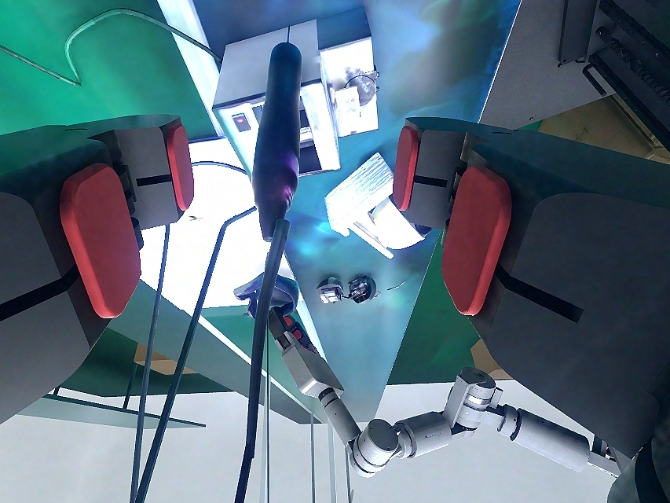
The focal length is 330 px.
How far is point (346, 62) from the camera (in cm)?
39.3
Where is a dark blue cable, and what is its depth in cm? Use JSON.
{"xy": [171, 394], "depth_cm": 26.0}
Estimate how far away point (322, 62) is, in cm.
39.3
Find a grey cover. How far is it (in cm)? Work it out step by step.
Position in the image: (370, 288)
Endpoints: (347, 298), (375, 282)
Size in pixels = sqrt((375 - 347)^2 + (298 - 282)^2) = 32 px
Real size: about 10.1 cm
Distance from the camera = focal length * real size / size in pixels = 330 * 10.1 / 32 = 104.2 cm
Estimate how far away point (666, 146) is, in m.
0.591
